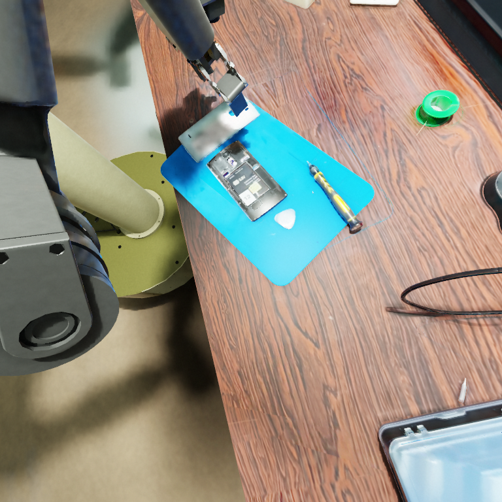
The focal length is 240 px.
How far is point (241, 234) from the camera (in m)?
0.381
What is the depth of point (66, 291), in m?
0.113
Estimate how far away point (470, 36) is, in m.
0.352
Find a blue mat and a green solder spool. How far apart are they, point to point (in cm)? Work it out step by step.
Blue mat: at (273, 150), depth ≈ 40.1 cm
Green solder spool: at (444, 102), depth ≈ 35.1 cm
Difference in the image plane ≈ 24.3 cm
Depth difference = 40.1 - 35.1 = 5.0 cm
Total distance = √(difference in the image plane² + depth difference²) = √(24.3² + 5.0²) = 24.8 cm
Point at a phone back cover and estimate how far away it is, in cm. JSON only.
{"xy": [202, 138], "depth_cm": 42.8}
